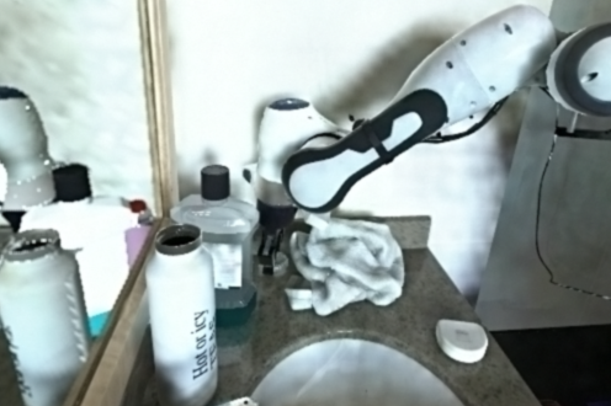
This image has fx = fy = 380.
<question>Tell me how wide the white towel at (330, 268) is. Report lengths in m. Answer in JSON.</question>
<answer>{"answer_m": 0.227}</answer>
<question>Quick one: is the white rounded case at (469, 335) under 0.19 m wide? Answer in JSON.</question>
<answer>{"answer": true}</answer>
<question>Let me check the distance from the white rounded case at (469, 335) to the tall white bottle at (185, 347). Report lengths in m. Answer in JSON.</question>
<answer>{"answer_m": 0.439}</answer>
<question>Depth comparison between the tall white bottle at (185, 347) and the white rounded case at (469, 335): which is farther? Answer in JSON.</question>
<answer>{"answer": "white rounded case"}</answer>
